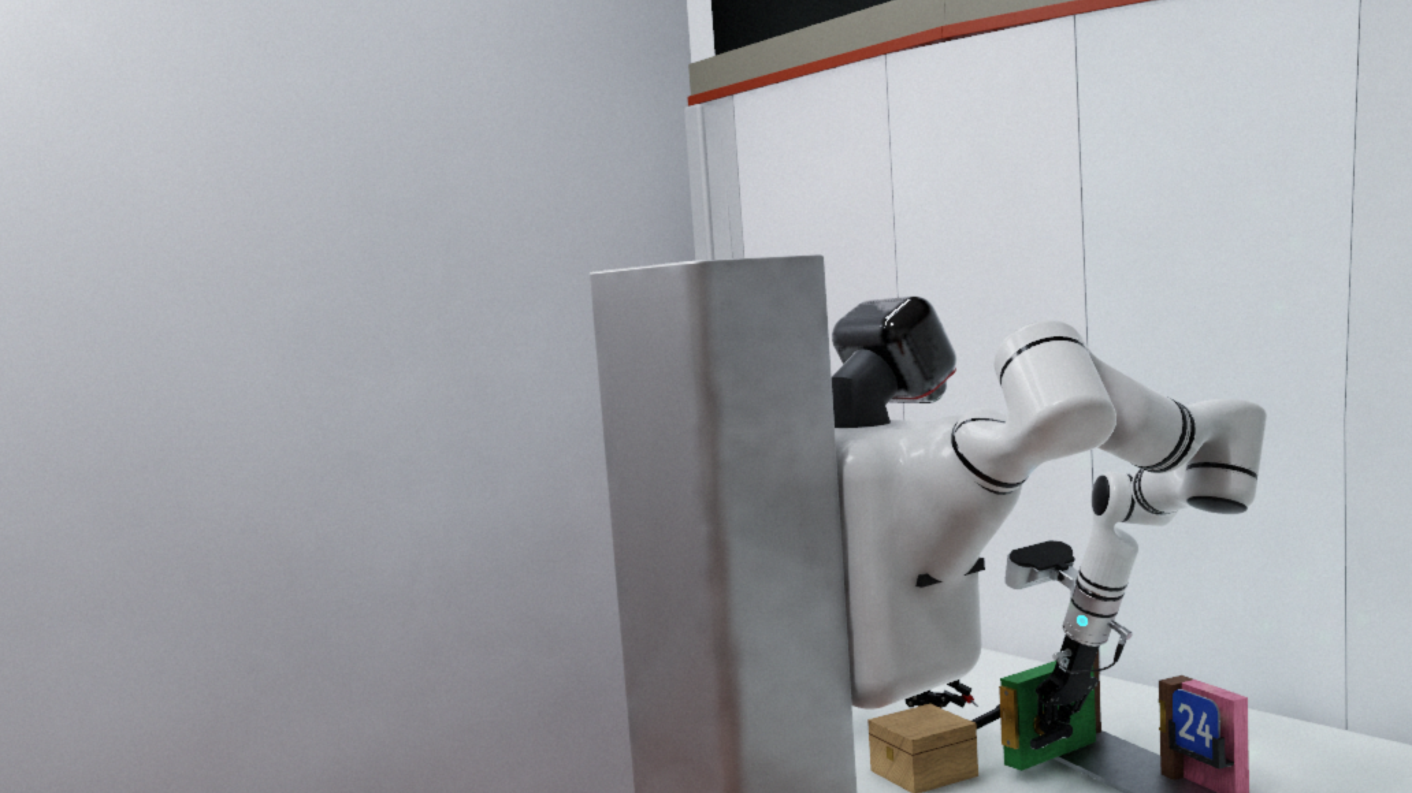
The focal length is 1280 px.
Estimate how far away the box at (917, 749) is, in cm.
166.6
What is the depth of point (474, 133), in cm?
234.2
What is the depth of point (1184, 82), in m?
1.755
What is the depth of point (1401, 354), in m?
1.586
